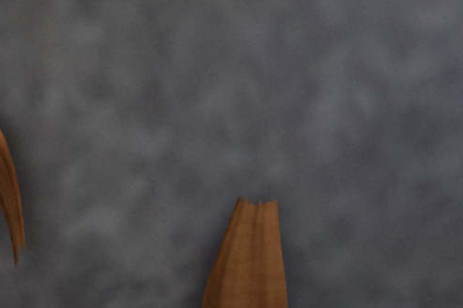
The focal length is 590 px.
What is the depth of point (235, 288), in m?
0.195
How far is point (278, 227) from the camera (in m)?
0.201
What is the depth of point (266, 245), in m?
0.198
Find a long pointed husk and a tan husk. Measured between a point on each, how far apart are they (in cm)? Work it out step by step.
Long pointed husk: pixel (6, 191), depth ≈ 19.6 cm
Tan husk: pixel (240, 287), depth ≈ 19.6 cm
Offset in the image plane ≈ 8.3 cm
Depth offset = 19.6 - 19.6 = 0.0 cm
Straight-line distance = √(offset in the image plane² + depth offset²) = √(8.3² + 0.0²) = 8.3 cm
